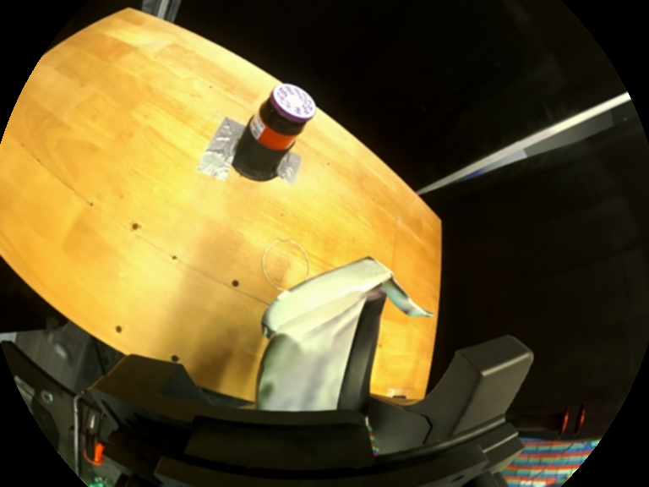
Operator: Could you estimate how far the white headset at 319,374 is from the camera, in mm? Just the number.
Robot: 87
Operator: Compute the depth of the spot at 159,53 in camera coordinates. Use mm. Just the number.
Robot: 281
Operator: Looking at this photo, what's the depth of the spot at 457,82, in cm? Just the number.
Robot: 52
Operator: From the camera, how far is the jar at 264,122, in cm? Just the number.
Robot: 27
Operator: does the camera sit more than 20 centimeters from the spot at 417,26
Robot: yes
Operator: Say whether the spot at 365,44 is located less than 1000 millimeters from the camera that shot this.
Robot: yes
